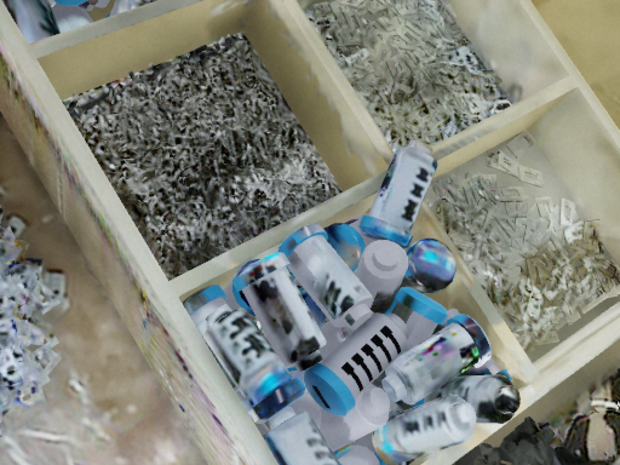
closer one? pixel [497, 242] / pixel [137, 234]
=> Pixel [137, 234].
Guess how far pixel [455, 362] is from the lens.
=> ~0.30 m.
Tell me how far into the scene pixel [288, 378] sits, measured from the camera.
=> ~0.28 m.
